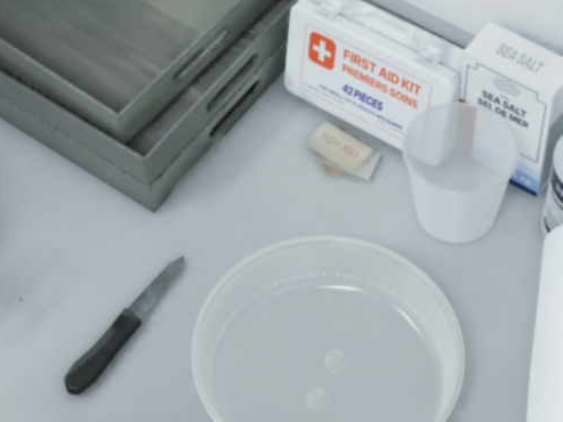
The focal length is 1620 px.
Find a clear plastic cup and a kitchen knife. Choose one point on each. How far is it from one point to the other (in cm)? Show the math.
Clear plastic cup: pixel (452, 192), depth ≈ 156.1 cm
Kitchen knife: pixel (127, 323), depth ≈ 162.7 cm
Gap across the image ≈ 34.1 cm
Depth gap = 162.7 - 156.1 = 6.6 cm
Total distance = √(gap across the image² + depth gap²) = √(34.1² + 6.6²) = 34.7 cm
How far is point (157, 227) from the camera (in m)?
1.709
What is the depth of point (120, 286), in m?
1.669
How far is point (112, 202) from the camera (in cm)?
173.6
